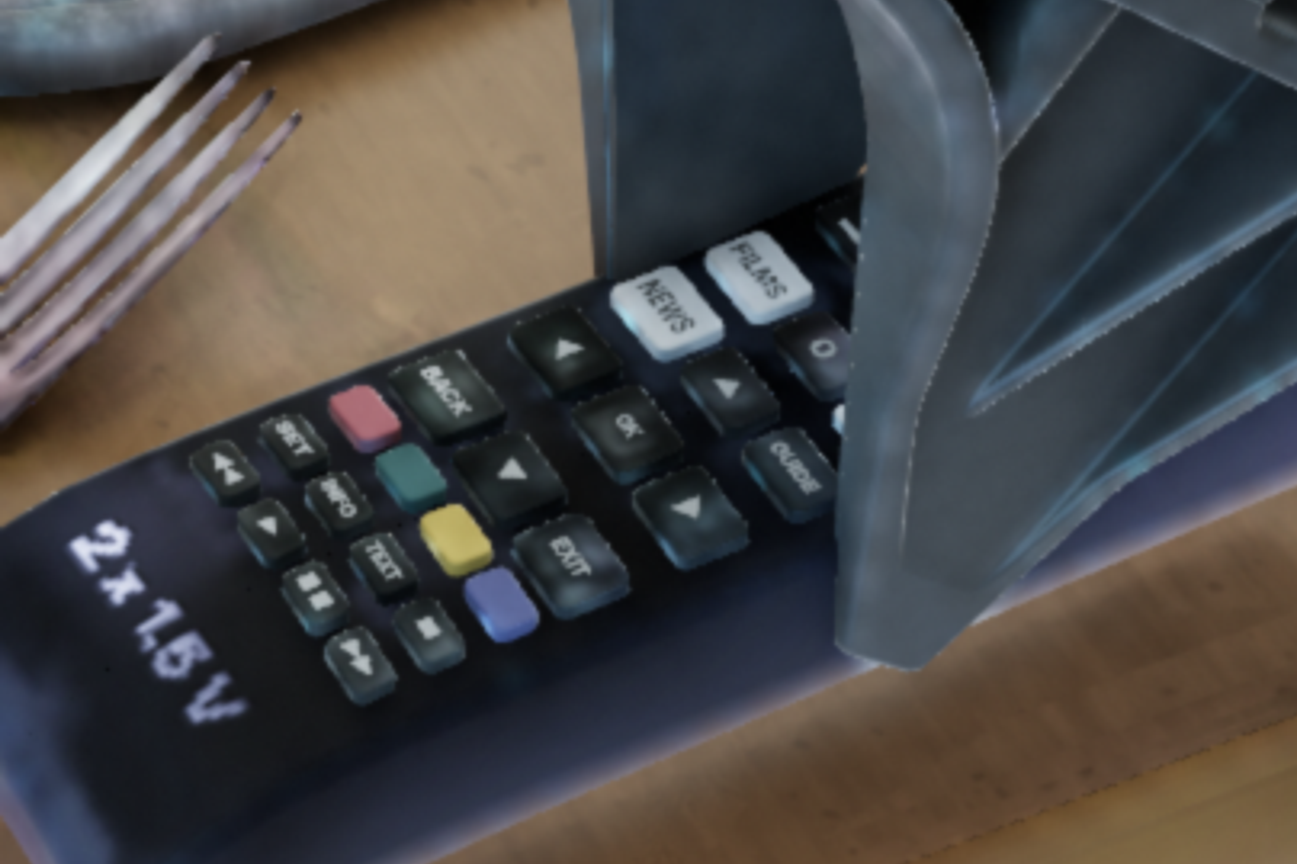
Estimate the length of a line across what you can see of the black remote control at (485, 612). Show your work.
Actual size ≈ 4.5 cm
Edge pixels: (372, 363), (570, 799)
Apparent size = √((570 − 372)² + (799 − 363)²) = 479 px
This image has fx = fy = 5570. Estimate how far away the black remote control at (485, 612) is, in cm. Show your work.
Distance from the camera = focal length × actual size ÷ apparent size = 5570 × 4.5 ÷ 479 = 52.3 cm
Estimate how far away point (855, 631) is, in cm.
51.4
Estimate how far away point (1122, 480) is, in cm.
51.5
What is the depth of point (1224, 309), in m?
0.51
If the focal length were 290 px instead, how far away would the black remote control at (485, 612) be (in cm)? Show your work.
Distance from the camera = focal length × actual size ÷ apparent size = 290 × 4.5 ÷ 479 = 2.7 cm
